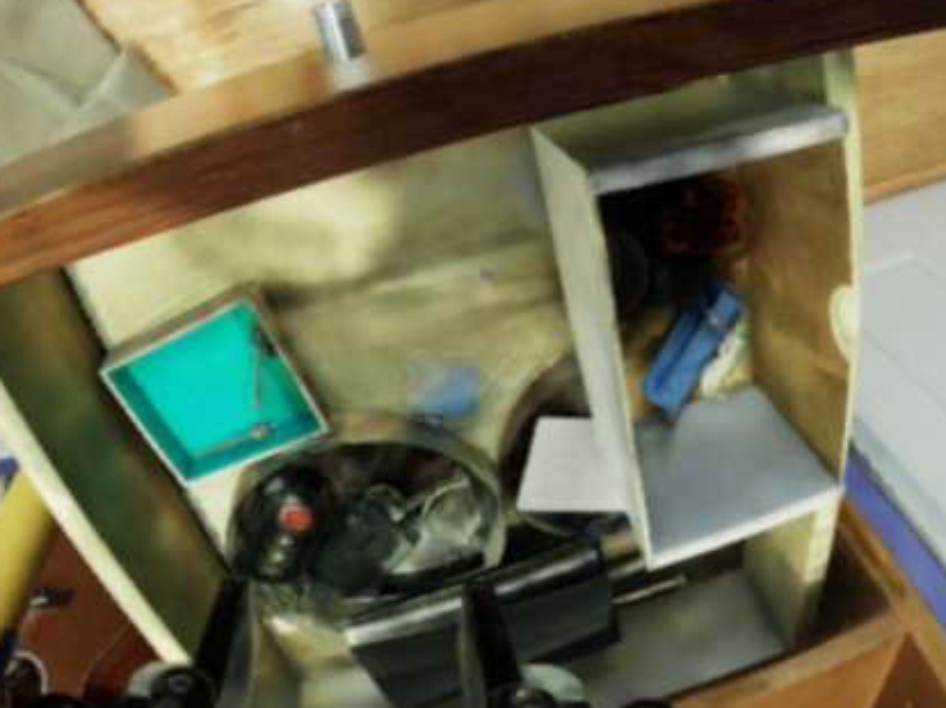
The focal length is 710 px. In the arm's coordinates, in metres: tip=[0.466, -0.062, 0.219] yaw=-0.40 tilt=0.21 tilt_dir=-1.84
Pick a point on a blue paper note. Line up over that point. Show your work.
Blue paper note: pixel (442, 393)
Going straight down, the gripper lands at: (353, 315)
Gap right in the image ≈ 0.037 m
Gap up in the image ≈ -0.036 m
Image right, in the arm's axes = (cos(yaw), sin(yaw)) = (cos(-0.40), sin(-0.40)) = (0.921, -0.389)
Image up, in the arm's axes = (-sin(yaw), cos(yaw)) = (0.389, 0.921)
Move = gap right * image right + gap up * image up = 0.037 * (0.921, -0.389) + (-0.036) * (0.389, 0.921) = (0.020, -0.048) m
Goal = tip + move = (0.466, -0.062) + (0.020, -0.048) = (0.486, -0.110) m
Length of the move = sqrt(0.020^2 + (-0.048)^2) = 0.052 m
Already lined up (within 0.02 m)? 0.052 >= 0.02, so no
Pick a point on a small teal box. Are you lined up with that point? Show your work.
Small teal box: pixel (193, 377)
Going straight down, the gripper lands at: (353, 315)
Gap right in the image ≈ -0.069 m
Gap up in the image ≈ -0.028 m
Image right, in the arm's axes = (cos(yaw), sin(yaw)) = (cos(-0.40), sin(-0.40)) = (0.921, -0.389)
Image up, in the arm's axes = (-sin(yaw), cos(yaw)) = (0.389, 0.921)
Move = gap right * image right + gap up * image up = -0.069 * (0.921, -0.389) + (-0.028) * (0.389, 0.921) = (-0.074, 0.001) m
Goal = tip + move = (0.466, -0.062) + (-0.074, 0.001) = (0.392, -0.061) m
Length of the move = sqrt((-0.074)^2 + 0.001^2) = 0.074 m
Lined up (within 0.02 m)? 0.074 >= 0.02, so no
